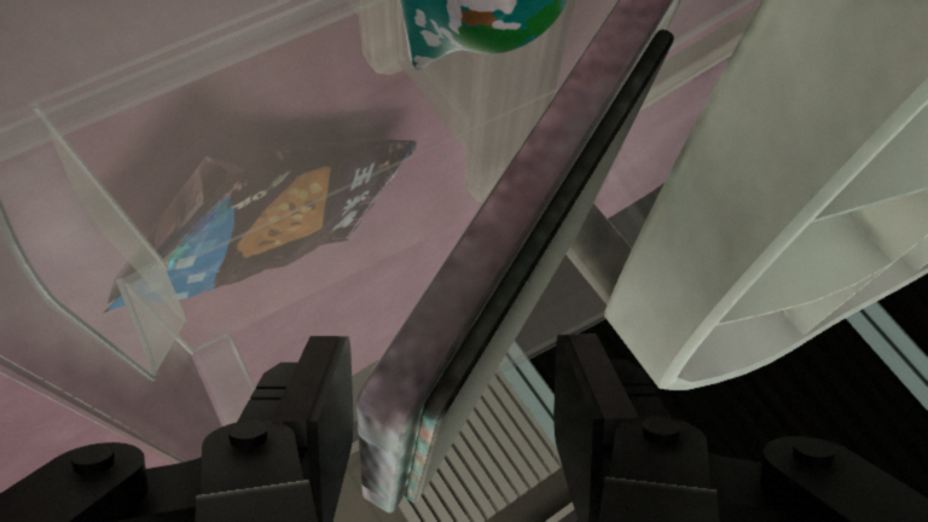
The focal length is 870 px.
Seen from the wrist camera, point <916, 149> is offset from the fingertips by 8.8 cm to the right.
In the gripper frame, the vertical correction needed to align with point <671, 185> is 3.0 cm up.
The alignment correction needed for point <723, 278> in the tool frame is 5.3 cm to the right and 1.7 cm up.
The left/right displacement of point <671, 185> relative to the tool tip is 4.8 cm to the right.
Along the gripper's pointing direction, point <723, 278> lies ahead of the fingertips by 1.7 cm.
